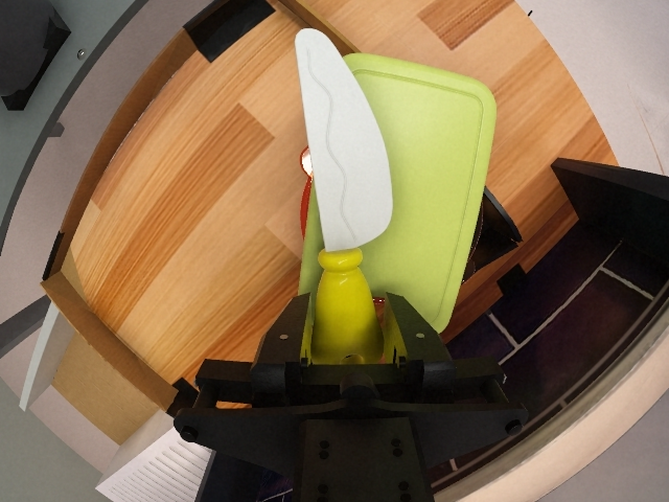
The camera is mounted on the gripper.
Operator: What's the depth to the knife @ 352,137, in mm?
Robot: 110
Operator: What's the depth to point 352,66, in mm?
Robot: 120
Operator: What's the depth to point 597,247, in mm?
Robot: 165
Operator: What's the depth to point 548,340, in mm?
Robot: 154
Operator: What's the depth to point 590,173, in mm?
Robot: 144
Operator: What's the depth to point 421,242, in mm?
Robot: 143
